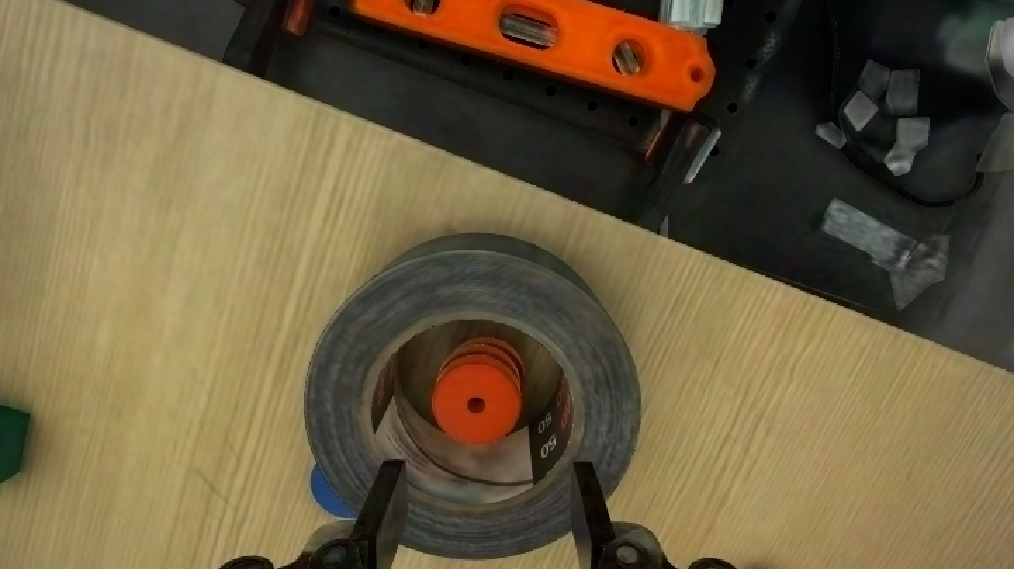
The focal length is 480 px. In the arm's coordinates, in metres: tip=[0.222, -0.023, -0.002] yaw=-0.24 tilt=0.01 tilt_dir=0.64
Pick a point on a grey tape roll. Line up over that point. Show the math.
Grey tape roll: pixel (352, 405)
Spot straight below the gripper: (491, 425)
Gap right in the image ~ -0.052 m
Gap up in the image ~ 0.017 m
Image right, in the arm's axes = (cos(yaw), sin(yaw)) = (cos(-0.24), sin(-0.24)) = (0.971, -0.238)
Image up, in the arm's axes = (-sin(yaw), cos(yaw)) = (0.238, 0.971)
Move = gap right * image right + gap up * image up = -0.052 * (0.971, -0.238) + 0.017 * (0.238, 0.971) = (-0.046, 0.029) m
Goal = tip + move = (0.222, -0.023) + (-0.046, 0.029) = (0.176, 0.006) m
Distance to move = sqrt((-0.046)**2 + 0.029**2) = 0.054 m
Already lined up (within 0.02 m)? 0.054 >= 0.02, so no
